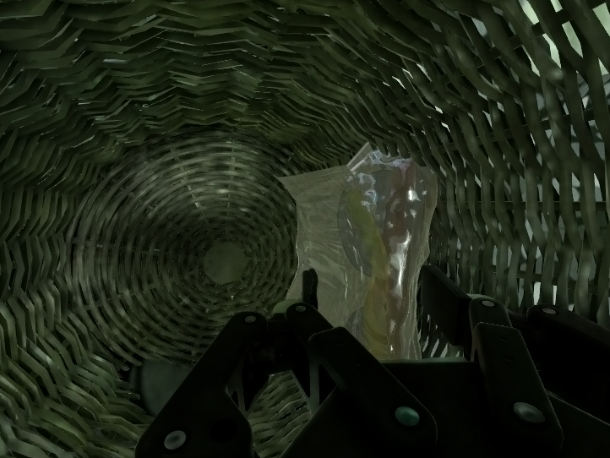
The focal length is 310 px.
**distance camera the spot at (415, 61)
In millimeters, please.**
Approx. 106 mm

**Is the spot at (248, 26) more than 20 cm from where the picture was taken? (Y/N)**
N

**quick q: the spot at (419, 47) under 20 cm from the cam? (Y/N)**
Y

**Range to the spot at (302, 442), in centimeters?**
Approx. 6.6 cm

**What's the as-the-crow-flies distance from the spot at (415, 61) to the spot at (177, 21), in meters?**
Approx. 0.080 m

